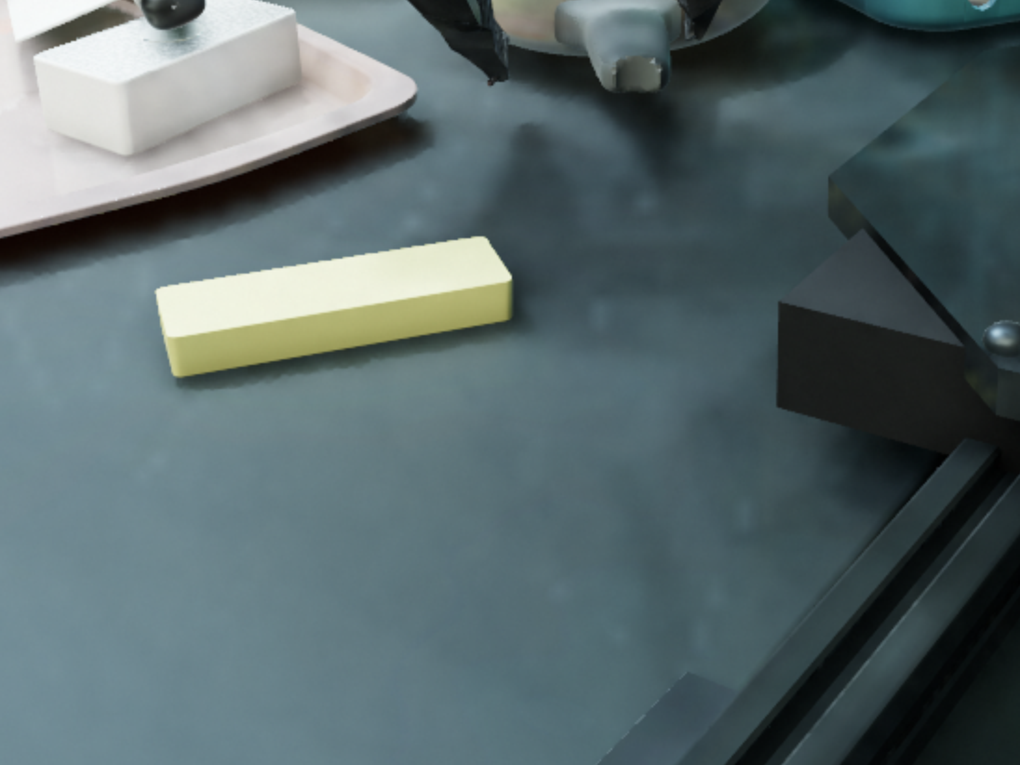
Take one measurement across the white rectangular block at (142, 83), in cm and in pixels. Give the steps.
Real span ≈ 7.6 cm
Edges: (44, 118), (297, 30)
Apparent span = sqrt((297 - 44)^2 + (118 - 30)^2) = 268 px
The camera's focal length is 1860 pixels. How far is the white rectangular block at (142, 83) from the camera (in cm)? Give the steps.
Depth = focal length * real span / apparent span = 1860 * 7.6 / 268 = 52.7 cm
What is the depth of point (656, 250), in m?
0.442
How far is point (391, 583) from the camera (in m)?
0.326
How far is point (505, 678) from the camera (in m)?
0.302
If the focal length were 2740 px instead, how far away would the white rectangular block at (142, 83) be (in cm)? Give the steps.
Depth = focal length * real span / apparent span = 2740 * 7.6 / 268 = 77.7 cm
